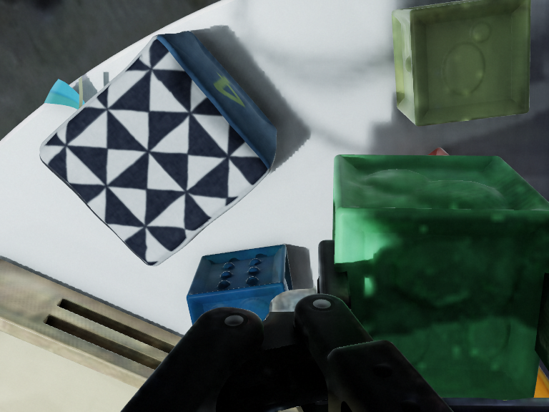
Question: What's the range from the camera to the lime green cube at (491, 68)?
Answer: about 265 millimetres

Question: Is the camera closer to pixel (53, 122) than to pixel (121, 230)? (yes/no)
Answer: no

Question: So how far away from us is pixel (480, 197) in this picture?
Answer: about 151 millimetres

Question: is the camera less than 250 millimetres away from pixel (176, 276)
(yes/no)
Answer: no

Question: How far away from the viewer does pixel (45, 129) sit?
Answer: about 333 millimetres

